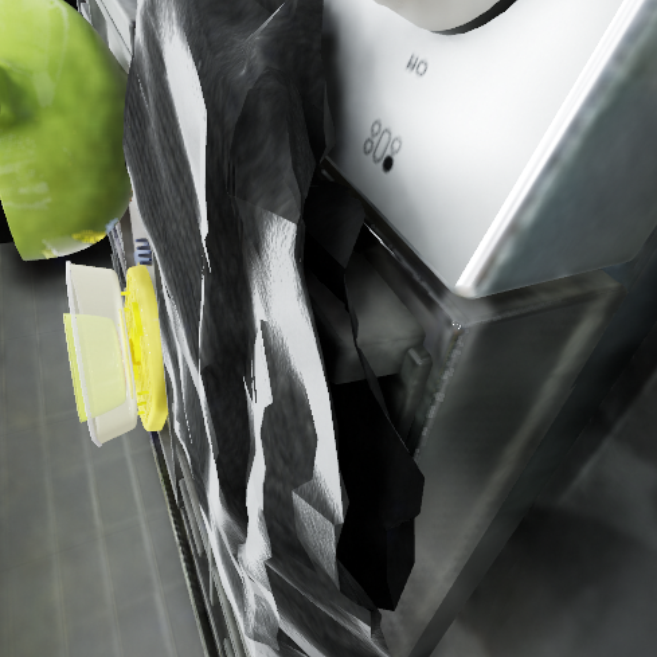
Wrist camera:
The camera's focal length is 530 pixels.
(1) Which has the larger depth value, the black cloth located at 211,27 or the green bowl located at 65,151? Use a full sentence.
Solution: Seen from the camera, of the black cloth located at 211,27 and the green bowl located at 65,151 the further one is the green bowl.
(2) Nearer to camera: the spot at pixel 202,321, or the plastic container located at 118,401? Use a full sentence.
Solution: Of the spot at pixel 202,321 and the plastic container located at 118,401, the shallower in depth is the spot at pixel 202,321.
(3) Between the black cloth located at 211,27 and the plastic container located at 118,401, how far is it (millimeters)? Use a full sentence.
Solution: Between the plastic container located at 118,401 and the black cloth located at 211,27, the distance is 389 mm.
(4) How far off is the spot at pixel 398,221 from whoever took this picture (millimeters)? Use a full sentence.
Solution: Along the camera's viewing axis, the spot at pixel 398,221 is 120 mm out.
(5) is the spot at pixel 230,83 closer than 160 mm to the camera
Return a boolean.
Solution: True
(6) What's the distance between the spot at pixel 202,321 and the spot at pixel 375,391 (millimeters)? Use a full sentence.
Solution: The Euclidean distance from the spot at pixel 202,321 to the spot at pixel 375,391 measures 72 mm.
(7) need distance the spot at pixel 230,83 to the green bowl located at 65,151
Measure in millimeters. Use a full sentence.
Solution: The spot at pixel 230,83 and the green bowl located at 65,151 sit about 250 mm from each other.
(8) please estimate depth for the spot at pixel 198,325
Measure in millimeters. Use a full sentence.
Solution: The spot at pixel 198,325 sits 193 mm from the camera.
